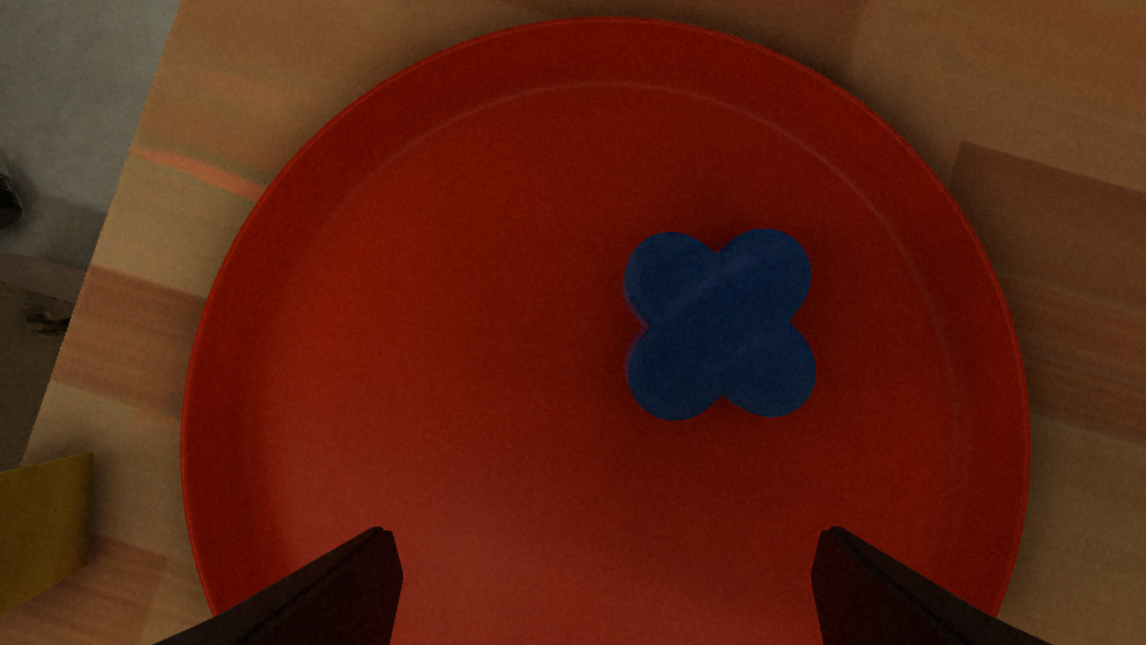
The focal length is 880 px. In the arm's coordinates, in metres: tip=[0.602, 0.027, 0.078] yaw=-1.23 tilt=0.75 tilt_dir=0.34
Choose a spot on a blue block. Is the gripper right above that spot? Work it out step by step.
Blue block: pixel (683, 359)
Spot straight below the gripper: (611, 461)
Error right in the picture: about 0.014 m
Error up in the picture: about 0.025 m
Picture right, in the arm's axes = (cos(yaw), sin(yaw)) = (cos(-1.23), sin(-1.23)) = (0.334, -0.942)
Picture up, in the arm's axes = (-sin(yaw), cos(yaw)) = (0.942, 0.334)
Move = error right * picture right + error up * picture up = 0.014 * (0.334, -0.942) + 0.025 * (0.942, 0.334) = (0.028, -0.005) m
Target = tip + move = (0.602, 0.027) + (0.028, -0.005) = (0.630, 0.022) m
Distance to move = sqrt(0.028^2 + (-0.005)^2) = 0.028 m
Lined up (within 0.02 m)? 0.028 >= 0.02, so no
